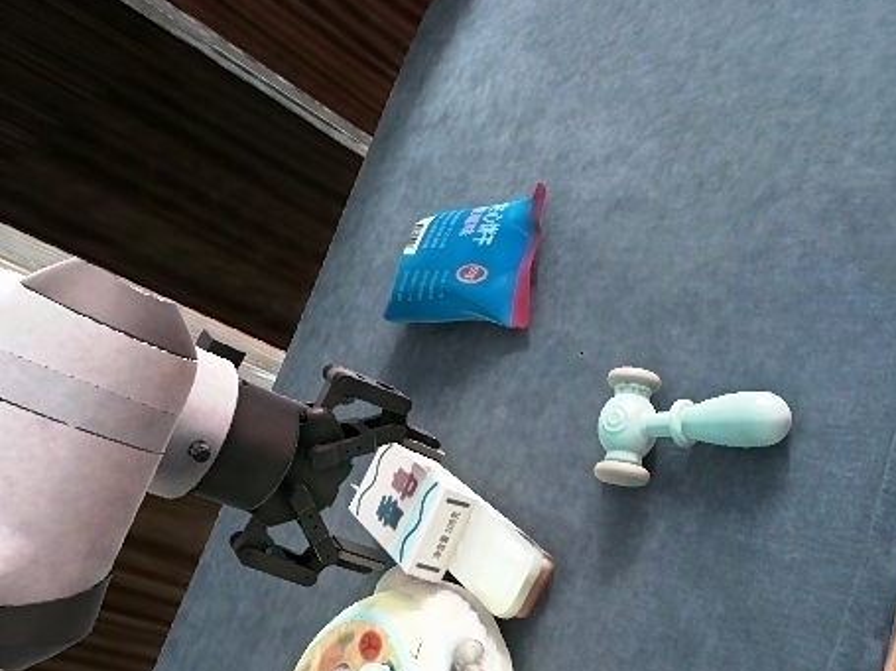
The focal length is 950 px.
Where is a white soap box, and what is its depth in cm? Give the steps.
Pixel: (412, 514)
Edges: (384, 548), (443, 472)
Span in the image = sqrt((443 - 384)**2 + (548 - 472)**2) = 96 px
Actual span ~ 6.5 cm
Depth = focal length * actual span / span in the image = 950 * 6.5 / 96 = 64.3 cm
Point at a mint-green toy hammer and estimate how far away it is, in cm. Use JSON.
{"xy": [743, 410], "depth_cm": 52.0}
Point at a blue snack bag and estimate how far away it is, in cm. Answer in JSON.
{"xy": [463, 280], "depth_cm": 75.2}
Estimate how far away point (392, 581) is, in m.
0.684
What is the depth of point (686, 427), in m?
0.551
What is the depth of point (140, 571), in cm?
105.5
